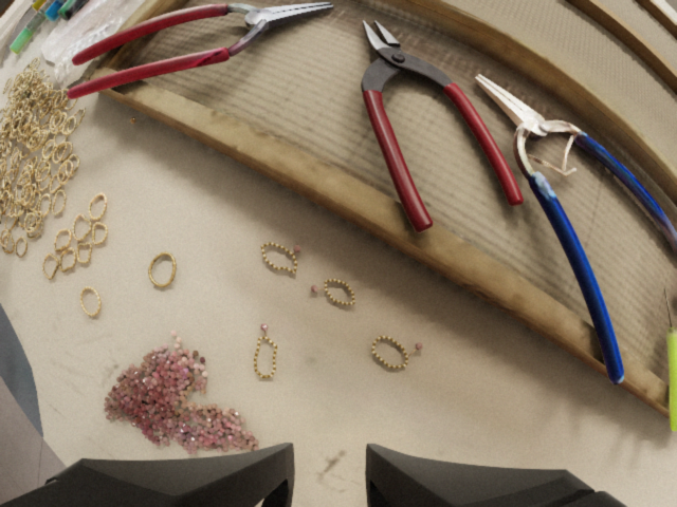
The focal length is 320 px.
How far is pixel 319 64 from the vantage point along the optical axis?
5.74 inches

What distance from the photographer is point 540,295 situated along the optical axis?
0.114 meters

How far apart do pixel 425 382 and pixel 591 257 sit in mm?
107

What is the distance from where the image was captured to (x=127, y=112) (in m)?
0.153

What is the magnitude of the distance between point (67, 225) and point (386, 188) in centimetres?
18.5

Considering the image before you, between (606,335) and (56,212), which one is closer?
(606,335)

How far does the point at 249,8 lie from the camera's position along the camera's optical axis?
5.51 inches

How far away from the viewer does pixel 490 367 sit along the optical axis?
0.132 metres

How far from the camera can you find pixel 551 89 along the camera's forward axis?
0.452 feet

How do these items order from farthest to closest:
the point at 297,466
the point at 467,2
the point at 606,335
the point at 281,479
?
1. the point at 467,2
2. the point at 297,466
3. the point at 606,335
4. the point at 281,479

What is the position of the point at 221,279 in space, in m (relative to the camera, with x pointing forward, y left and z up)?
(0.139, 0.053, -0.012)

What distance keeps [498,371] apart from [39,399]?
27.7cm

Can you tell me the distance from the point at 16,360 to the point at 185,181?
186 mm

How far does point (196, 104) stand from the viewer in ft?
0.420

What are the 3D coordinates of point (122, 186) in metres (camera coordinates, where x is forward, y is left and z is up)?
(0.147, 0.119, 0.037)

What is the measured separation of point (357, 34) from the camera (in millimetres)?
149

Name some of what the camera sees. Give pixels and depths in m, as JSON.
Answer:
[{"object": "red handled pliers", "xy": [254, 18], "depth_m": 0.138}, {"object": "gold ring", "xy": [420, 345], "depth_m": 0.130}]

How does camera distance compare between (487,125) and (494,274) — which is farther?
(487,125)
